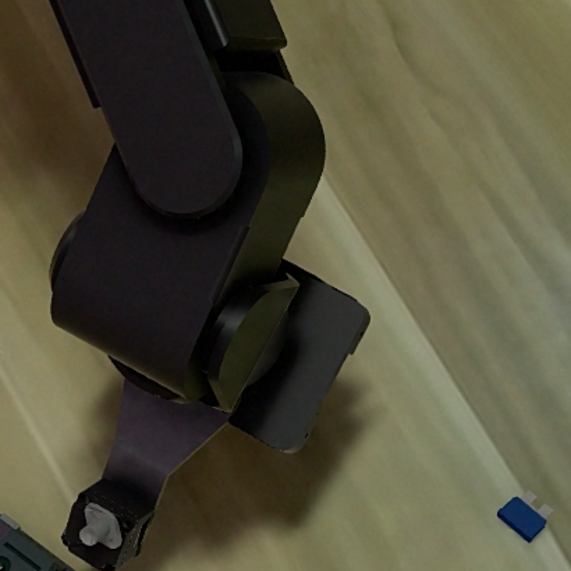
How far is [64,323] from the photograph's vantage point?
0.879 meters

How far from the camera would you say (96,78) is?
843 mm

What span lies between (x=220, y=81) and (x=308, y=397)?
16.5 cm

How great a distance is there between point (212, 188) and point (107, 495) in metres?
0.175

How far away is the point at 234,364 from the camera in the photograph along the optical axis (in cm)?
87.5

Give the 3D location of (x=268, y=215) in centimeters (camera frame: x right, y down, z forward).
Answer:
(-0.6, -2.4, 85.5)

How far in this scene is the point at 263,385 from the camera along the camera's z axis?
37.60 inches

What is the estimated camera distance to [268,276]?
2.922ft

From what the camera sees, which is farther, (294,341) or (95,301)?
(294,341)

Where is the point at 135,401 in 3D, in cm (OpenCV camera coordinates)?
(-5.9, 4.6, 96.3)

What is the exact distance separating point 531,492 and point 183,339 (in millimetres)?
239

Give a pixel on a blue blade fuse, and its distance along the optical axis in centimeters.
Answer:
[531,521], 102.6 centimeters

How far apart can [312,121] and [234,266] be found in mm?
67

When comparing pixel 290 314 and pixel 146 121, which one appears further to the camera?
pixel 290 314

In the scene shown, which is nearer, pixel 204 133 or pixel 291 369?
pixel 204 133

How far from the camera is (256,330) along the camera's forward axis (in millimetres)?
880

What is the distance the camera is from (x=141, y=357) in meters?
0.866

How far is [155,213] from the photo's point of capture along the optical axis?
85.2 centimetres
